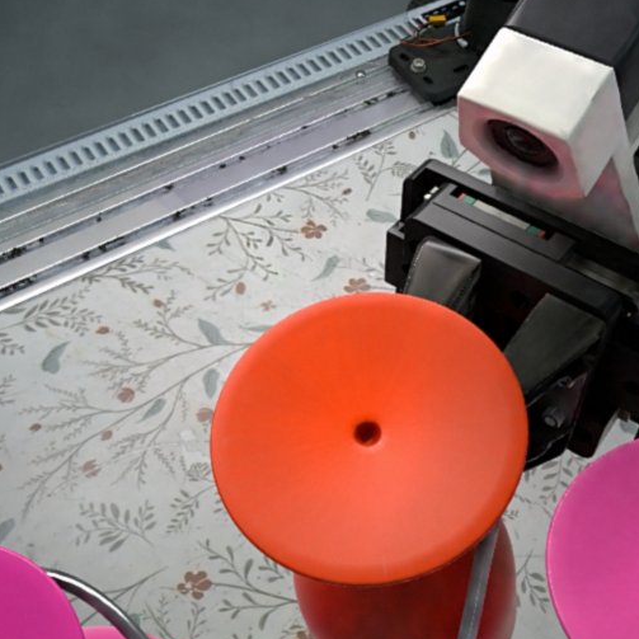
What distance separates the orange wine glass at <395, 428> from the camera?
about 8.4 in

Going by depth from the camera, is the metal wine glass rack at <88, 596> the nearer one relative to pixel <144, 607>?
yes

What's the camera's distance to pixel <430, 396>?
about 8.5 in

